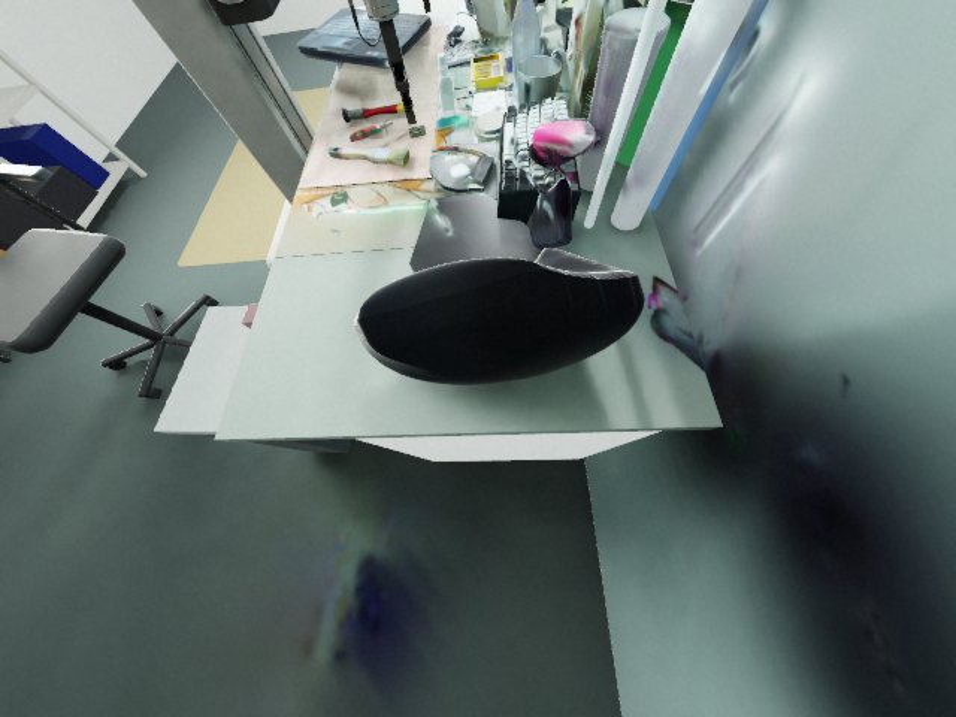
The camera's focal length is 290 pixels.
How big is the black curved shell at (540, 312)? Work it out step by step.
Actual span ≈ 30.6 cm
Edges: (360, 339), (645, 298)
Span in pixels = √((645 - 360)² + (339 - 298)²) = 288 px
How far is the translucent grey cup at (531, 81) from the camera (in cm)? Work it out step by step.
Actual span ≈ 8.0 cm
Edges: (516, 81), (558, 81)
Span in pixels = 558 - 516 = 42 px
Depth = focal length · actual span / span in pixels = 290 · 8.0 / 42 = 55.2 cm
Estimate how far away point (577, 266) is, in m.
0.370
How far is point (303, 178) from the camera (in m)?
0.653
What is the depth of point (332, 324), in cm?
49.8
